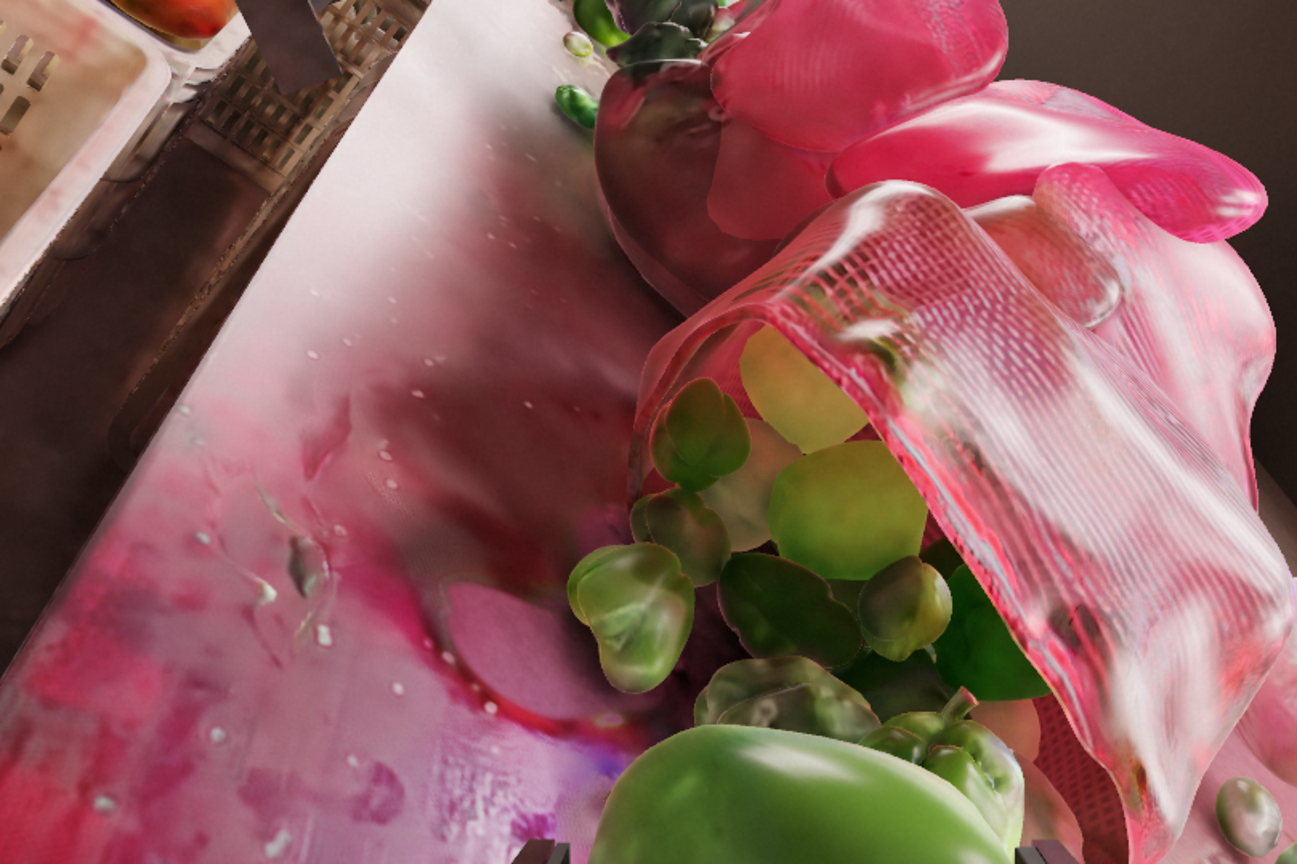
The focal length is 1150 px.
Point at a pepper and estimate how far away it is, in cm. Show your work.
Pixel: (654, 624)
Edges: (606, 546), (670, 671)
Apparent size = √((670 - 606)² + (671 - 546)²) = 140 px
Physical size ≈ 6.4 cm
Depth = focal length · physical size / apparent size = 1150 · 6.4 / 140 = 52.6 cm
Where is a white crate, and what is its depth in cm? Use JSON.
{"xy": [80, 129], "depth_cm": 74.7}
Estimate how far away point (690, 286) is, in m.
0.83
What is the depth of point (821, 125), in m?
0.75
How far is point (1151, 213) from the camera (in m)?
0.62
